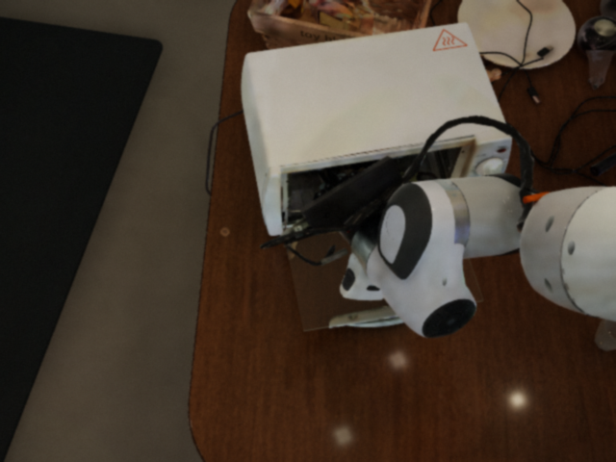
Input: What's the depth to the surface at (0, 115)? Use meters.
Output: 2.21 metres
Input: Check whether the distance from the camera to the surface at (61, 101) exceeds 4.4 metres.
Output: no
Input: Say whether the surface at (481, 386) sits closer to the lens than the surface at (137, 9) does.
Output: yes
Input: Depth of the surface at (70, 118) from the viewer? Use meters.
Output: 2.20 metres
